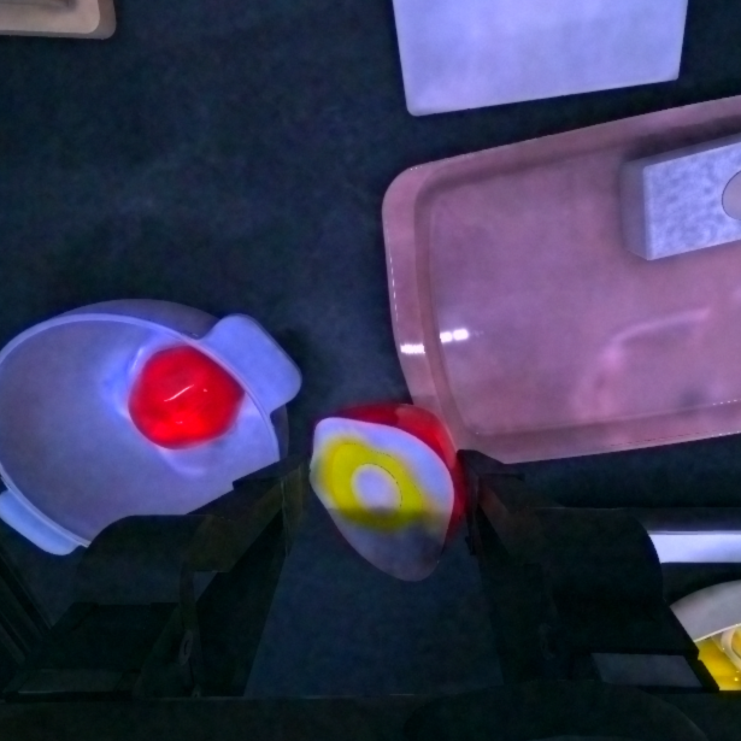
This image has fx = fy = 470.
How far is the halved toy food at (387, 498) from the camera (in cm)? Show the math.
Real size ≈ 5.4 cm
Endpoints: (387, 403), (387, 573)
Size in the image = 573 − 403 = 170 px
Depth = focal length × real size / size in the image = 470 × 5.4 / 170 = 14.9 cm
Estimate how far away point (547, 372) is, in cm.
22.9
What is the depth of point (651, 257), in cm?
18.4
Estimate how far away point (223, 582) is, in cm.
12.3
